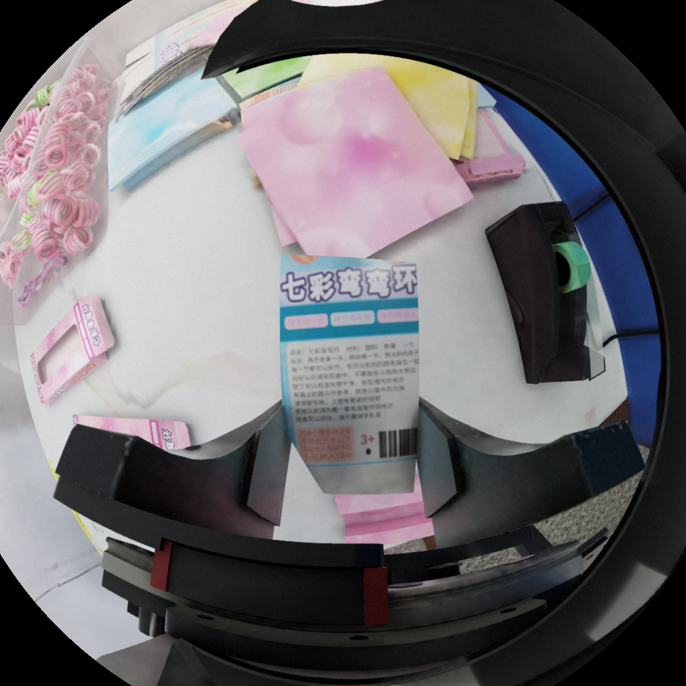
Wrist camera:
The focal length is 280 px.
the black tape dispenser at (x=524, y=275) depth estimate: 19.0 cm.
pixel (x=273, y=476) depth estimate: 10.5 cm.
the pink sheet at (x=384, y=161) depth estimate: 19.4 cm.
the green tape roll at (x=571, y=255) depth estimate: 14.7 cm.
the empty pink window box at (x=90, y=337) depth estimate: 22.0 cm.
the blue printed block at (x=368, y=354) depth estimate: 12.7 cm.
